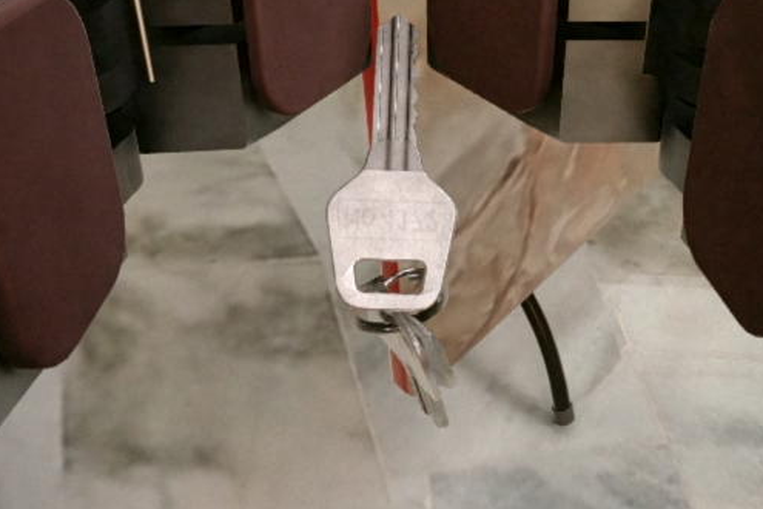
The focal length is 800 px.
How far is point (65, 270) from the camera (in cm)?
6.8
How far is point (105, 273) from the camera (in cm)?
7.6
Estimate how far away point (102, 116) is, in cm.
7.5
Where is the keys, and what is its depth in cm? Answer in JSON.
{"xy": [412, 230], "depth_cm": 13.4}
